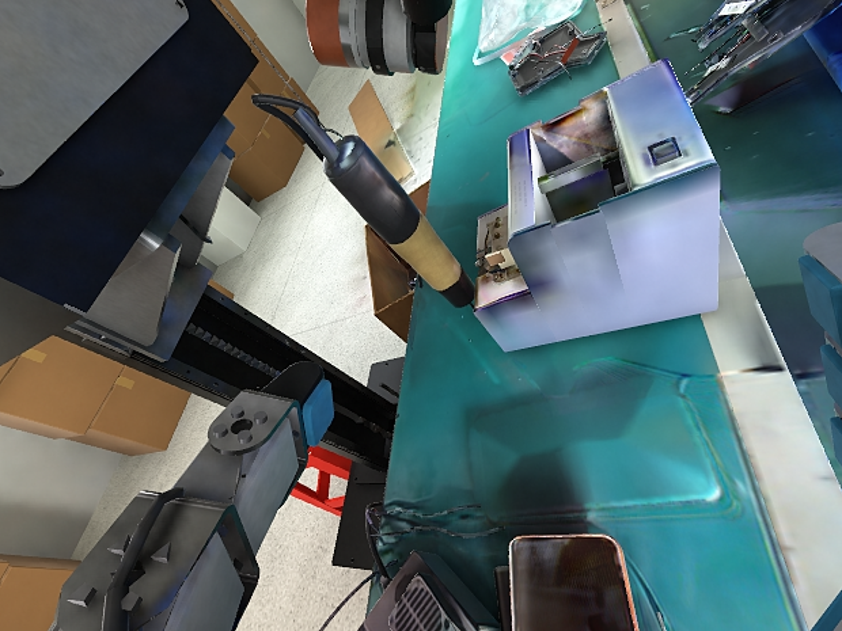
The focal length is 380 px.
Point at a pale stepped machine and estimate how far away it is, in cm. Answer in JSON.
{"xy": [547, 274], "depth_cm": 29.7}
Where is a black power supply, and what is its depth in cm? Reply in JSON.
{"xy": [435, 612], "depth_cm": 26.4}
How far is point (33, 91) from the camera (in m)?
0.210
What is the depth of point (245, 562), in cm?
11.0
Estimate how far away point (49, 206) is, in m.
0.210
